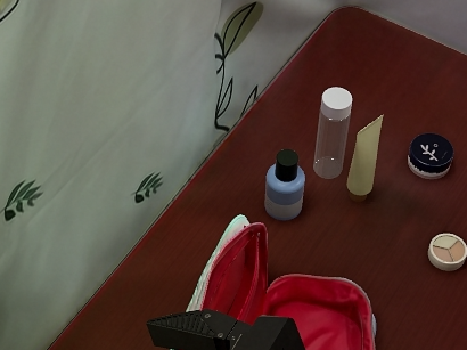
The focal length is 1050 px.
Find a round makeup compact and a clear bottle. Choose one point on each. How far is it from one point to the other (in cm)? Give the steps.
Round makeup compact: pixel (452, 255), depth ≈ 122.5 cm
Clear bottle: pixel (327, 165), depth ≈ 127.9 cm
Gap in the image plane ≈ 18.1 cm
Depth gap = 127.9 − 122.5 = 5.4 cm
Straight-line distance = √(gap in the image plane² + depth gap²) = √(18.1² + 5.4²) = 18.9 cm
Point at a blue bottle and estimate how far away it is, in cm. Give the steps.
Position in the image: (287, 208)
Edges: (265, 191), (302, 194)
Apparent span = √((302 − 265)² + (194 − 191)²) = 37 px
Physical span ≈ 4.4 cm
Distance = focal length × physical span ÷ apparent span = 1050 × 4.4 ÷ 37 = 124.9 cm
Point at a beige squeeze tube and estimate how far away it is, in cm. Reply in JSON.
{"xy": [362, 179], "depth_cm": 124.1}
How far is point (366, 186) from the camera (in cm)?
125.4
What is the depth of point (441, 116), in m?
1.380
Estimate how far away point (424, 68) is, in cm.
143.1
